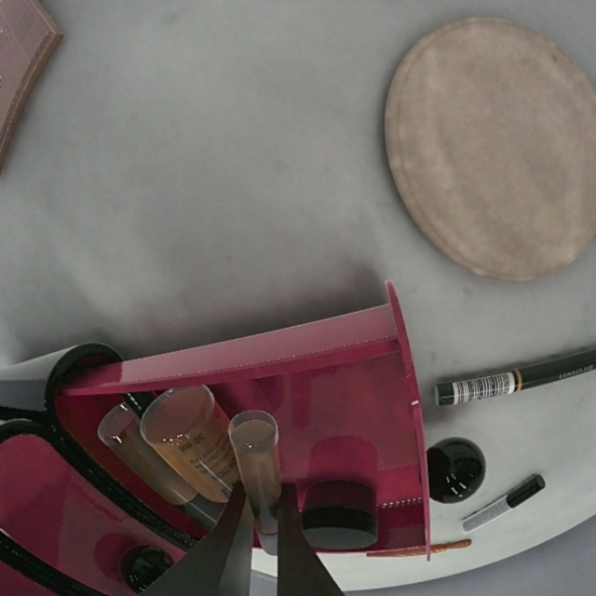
How far does the camera sit from the point at (273, 413) (cm)?
13.1

Which of the long dark makeup pencil at (560, 367) or the black round makeup jar at (351, 498) is the shorter distance from the camera?
long dark makeup pencil

What's the spatial distance between the beige round powder puff at (510, 193) and the black round makeup jar at (351, 498) (cm)?
16.2

Is the beige round powder puff at (510, 193) more distant from the camera than 3.4 cm?
Yes

the depth at the point at (16, 464) (cm)?
6.7

Is it the point at (126, 490) or the point at (162, 487) that's closer to the camera?
point at (126, 490)

Say the depth of the point at (102, 33). I need it in cm.
7.1

